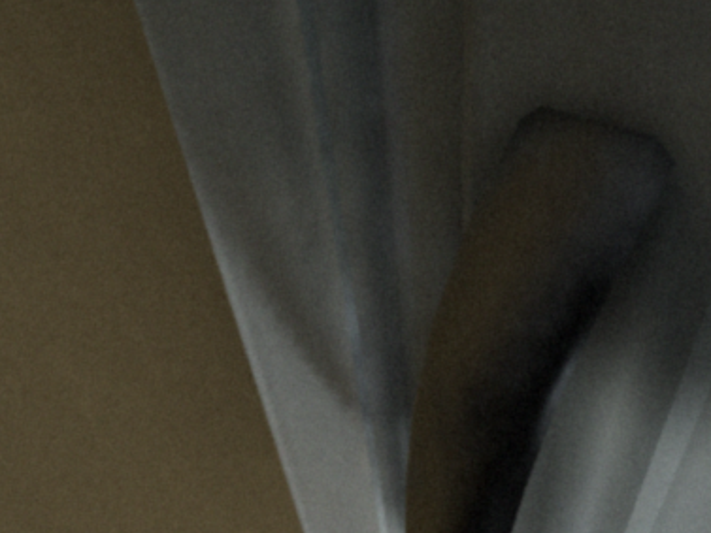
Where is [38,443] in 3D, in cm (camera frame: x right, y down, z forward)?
(-20.6, 12.0, 43.0)

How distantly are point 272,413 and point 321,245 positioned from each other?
0.083 m

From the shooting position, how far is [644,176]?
39 mm

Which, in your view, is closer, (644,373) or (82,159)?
(644,373)

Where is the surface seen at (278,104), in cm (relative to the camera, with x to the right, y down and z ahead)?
(-1.0, -2.4, 8.1)

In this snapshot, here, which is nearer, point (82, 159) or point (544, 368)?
point (544, 368)

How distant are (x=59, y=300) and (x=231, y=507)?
31.0 cm

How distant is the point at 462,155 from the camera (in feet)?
0.194

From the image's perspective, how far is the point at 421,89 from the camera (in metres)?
0.062

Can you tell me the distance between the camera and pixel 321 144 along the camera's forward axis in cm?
7.7

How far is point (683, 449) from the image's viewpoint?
54 millimetres

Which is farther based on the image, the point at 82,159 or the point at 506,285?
the point at 82,159

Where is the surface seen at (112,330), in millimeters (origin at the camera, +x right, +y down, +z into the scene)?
(-163, 44, 429)

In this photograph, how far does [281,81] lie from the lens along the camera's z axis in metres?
0.077

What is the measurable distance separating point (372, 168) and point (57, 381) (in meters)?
0.403

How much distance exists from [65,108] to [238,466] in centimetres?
37.6

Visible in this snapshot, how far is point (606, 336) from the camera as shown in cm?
5.3

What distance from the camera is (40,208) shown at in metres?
0.366

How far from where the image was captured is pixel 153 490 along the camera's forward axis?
1.695ft

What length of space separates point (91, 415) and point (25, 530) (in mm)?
90
